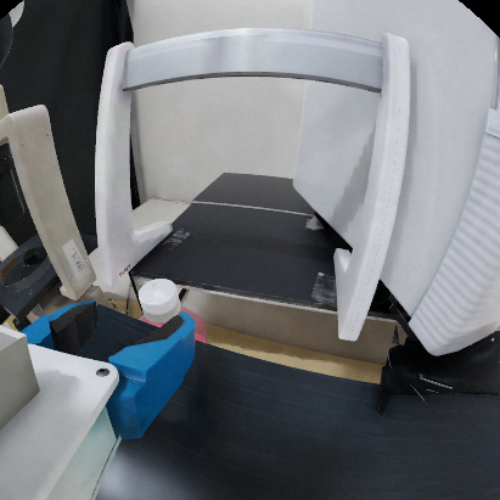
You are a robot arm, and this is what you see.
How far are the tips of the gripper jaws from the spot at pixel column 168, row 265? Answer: 138 mm.
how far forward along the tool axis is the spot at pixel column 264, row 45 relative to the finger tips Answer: 31 mm.
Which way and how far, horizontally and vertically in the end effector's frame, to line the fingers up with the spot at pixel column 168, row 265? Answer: Left: 15 mm, then up: 14 mm.
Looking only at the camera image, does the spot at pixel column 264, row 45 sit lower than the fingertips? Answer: No.
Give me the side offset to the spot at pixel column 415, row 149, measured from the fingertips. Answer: Right: 228 mm.
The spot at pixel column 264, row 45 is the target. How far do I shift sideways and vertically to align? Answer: Right: 104 mm, then up: 236 mm.
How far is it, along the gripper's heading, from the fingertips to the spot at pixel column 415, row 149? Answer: 15 mm.
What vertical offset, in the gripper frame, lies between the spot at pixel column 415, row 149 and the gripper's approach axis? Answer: Up: 148 mm.
